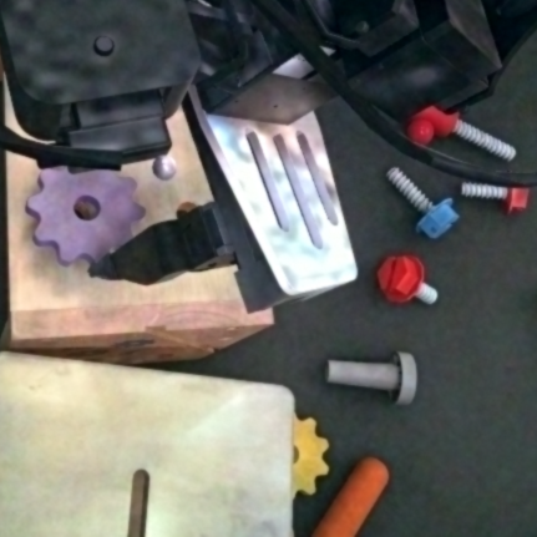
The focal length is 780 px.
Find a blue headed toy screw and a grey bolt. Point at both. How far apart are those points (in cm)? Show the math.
Blue headed toy screw: at (436, 213), depth ≈ 55.9 cm
Grey bolt: at (396, 374), depth ≈ 50.7 cm
Difference in the image plane ≈ 11.0 cm
Depth difference = 55.9 - 50.7 = 5.2 cm
Total distance = √(difference in the image plane² + depth difference²) = √(11.0² + 5.2²) = 12.2 cm
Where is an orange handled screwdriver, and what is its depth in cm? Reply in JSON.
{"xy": [363, 476], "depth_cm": 48.1}
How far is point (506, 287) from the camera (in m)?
0.589
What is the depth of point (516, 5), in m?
0.237
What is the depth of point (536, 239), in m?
0.615
